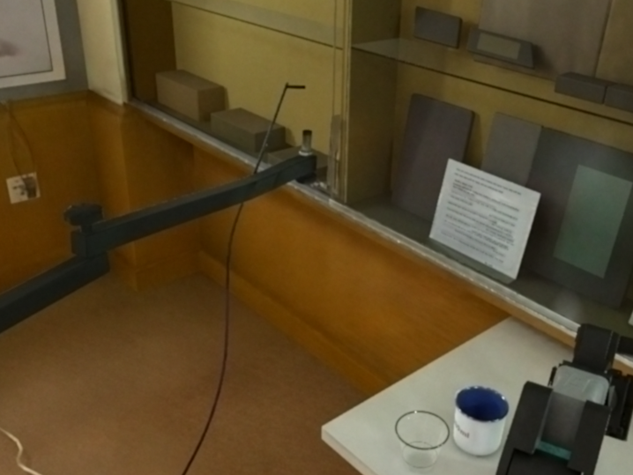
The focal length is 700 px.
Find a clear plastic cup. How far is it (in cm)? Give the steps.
Pixel: (428, 444)
Opposite edges: (404, 462), (431, 412)
Size in the image = sqrt((431 - 404)**2 + (462 - 412)**2) = 57 px
True size ~ 10.0 cm
Distance from the camera = focal length * true size / size in the image = 700 * 10.0 / 57 = 122.8 cm
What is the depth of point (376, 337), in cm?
247.3
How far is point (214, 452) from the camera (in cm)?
230.2
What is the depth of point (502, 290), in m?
1.588
